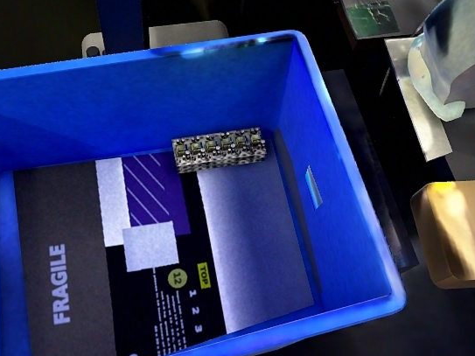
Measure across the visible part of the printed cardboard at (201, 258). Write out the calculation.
Actual size ~ 57.4 cm
Endpoints: (23, 281), (298, 246)
Size in the image = sqrt((298 - 23)**2 + (281 - 246)**2) = 277 px
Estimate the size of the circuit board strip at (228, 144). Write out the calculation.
Actual size ~ 20.1 cm
Endpoints: (174, 153), (264, 139)
Size in the image = sqrt((264 - 174)**2 + (153 - 139)**2) = 91 px
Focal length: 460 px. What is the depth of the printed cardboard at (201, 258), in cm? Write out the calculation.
Distance = focal length * actual size / size in the image = 460 * 57.4 / 277 = 95.3 cm
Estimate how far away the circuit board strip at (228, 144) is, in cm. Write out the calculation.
Distance = focal length * actual size / size in the image = 460 * 20.1 / 91 = 101.6 cm
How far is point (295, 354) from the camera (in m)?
1.265
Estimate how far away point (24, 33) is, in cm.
169.9
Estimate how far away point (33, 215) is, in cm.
99.8
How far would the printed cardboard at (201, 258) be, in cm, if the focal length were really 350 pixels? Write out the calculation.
Distance = focal length * actual size / size in the image = 350 * 57.4 / 277 = 72.5 cm
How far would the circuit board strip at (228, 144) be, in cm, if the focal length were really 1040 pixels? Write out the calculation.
Distance = focal length * actual size / size in the image = 1040 * 20.1 / 91 = 229.7 cm
